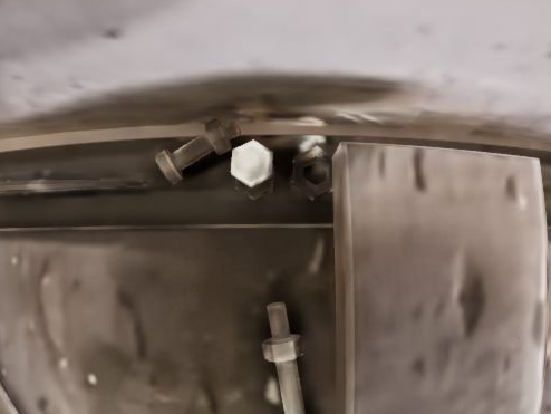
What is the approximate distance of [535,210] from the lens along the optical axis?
0.11 meters

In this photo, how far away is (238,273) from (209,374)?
3.4 cm

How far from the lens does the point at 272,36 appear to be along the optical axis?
10.2 cm

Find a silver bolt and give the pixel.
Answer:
(280, 349)

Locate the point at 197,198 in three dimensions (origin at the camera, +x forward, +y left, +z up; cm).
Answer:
(15.0, 3.0, 0.4)

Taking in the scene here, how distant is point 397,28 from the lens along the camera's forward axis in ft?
0.31

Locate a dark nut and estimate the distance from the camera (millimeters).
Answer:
[325,163], 145 millimeters

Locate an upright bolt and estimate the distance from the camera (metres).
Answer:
(248, 170), 0.125 metres

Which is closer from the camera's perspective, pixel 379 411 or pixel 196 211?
pixel 379 411

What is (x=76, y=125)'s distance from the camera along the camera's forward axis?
0.17 m

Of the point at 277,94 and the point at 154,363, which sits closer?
the point at 154,363

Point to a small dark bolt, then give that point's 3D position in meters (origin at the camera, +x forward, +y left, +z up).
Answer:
[220,143], at (0.143, 0.020, 0.023)

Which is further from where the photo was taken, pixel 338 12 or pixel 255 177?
pixel 255 177

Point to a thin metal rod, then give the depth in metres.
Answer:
[27,186], 0.146 metres

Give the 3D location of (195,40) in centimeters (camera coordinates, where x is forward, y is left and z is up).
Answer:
(10.4, 2.2, 4.7)

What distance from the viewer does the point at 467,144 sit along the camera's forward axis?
155 millimetres

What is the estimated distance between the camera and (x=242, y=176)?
125mm

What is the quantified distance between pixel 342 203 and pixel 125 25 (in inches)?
3.00

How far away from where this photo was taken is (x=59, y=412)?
116 mm

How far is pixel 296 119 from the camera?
16.5 centimetres

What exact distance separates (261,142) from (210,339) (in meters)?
0.08

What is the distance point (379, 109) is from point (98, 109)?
0.11 m
